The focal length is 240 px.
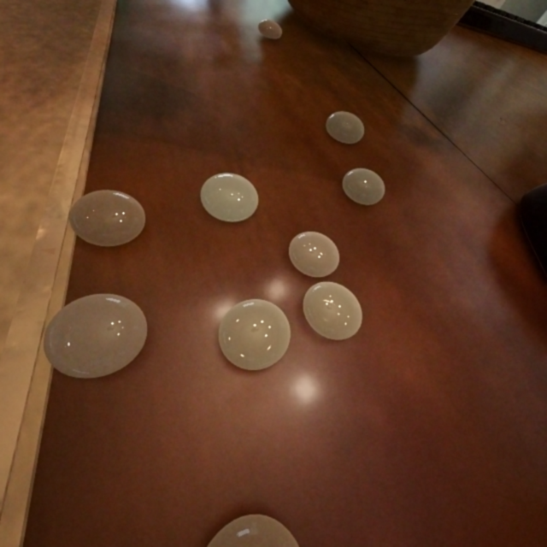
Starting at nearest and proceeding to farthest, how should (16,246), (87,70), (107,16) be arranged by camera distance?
(16,246) < (87,70) < (107,16)

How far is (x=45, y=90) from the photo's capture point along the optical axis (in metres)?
0.100

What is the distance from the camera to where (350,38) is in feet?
0.667

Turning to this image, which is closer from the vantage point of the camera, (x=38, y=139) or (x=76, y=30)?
(x=38, y=139)

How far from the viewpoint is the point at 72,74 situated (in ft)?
0.358

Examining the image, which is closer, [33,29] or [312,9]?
[33,29]

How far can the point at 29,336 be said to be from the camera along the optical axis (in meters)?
0.057

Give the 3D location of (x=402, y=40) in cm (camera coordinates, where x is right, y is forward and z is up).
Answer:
(10.7, 20.1, 19.3)

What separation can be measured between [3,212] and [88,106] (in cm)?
5.8

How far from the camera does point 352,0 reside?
0.580 ft

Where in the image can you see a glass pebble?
[81, 335]

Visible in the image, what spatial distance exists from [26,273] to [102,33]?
14.8 centimetres

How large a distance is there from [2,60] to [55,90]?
1.12 inches

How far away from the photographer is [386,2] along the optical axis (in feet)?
0.574

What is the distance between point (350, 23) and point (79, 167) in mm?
229

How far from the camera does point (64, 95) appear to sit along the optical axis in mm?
101

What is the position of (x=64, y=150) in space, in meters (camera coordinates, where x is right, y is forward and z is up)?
(-0.074, 0.086, 0.043)

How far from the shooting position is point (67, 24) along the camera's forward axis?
0.129 metres
